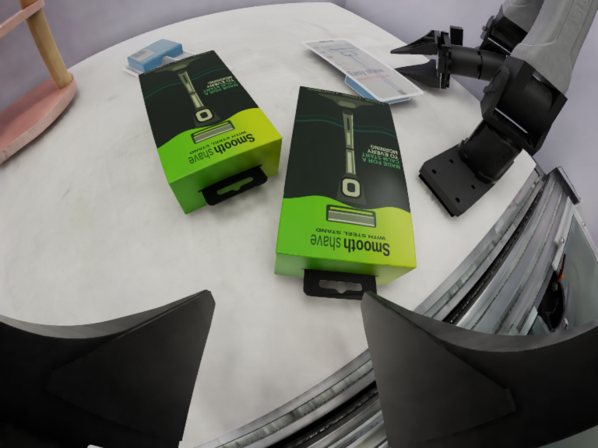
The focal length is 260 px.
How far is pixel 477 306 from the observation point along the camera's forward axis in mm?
212

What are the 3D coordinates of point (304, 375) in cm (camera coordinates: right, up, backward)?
(0.4, -11.4, -17.1)

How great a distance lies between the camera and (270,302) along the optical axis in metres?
0.194

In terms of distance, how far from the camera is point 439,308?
8.93 inches

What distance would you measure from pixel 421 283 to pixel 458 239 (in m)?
0.074

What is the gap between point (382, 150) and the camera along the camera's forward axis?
208 mm

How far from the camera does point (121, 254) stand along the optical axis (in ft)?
0.634

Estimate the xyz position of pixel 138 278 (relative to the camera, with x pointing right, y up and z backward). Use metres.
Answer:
(-0.136, -0.047, -0.187)

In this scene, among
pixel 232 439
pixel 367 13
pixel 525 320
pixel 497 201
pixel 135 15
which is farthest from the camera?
pixel 367 13

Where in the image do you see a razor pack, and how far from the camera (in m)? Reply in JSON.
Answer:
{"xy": [358, 69], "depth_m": 0.323}

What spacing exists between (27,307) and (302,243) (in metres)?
0.292

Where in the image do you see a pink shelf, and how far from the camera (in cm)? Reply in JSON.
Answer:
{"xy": [31, 110], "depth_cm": 23.0}

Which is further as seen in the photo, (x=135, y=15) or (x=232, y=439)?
(x=135, y=15)

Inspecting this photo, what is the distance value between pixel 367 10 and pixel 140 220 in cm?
79.3

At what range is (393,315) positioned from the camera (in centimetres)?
7.7

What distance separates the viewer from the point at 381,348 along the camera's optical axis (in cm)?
8.6

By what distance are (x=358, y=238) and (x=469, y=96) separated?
470 millimetres

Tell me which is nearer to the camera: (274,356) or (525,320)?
(274,356)

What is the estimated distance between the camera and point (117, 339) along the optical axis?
47 mm
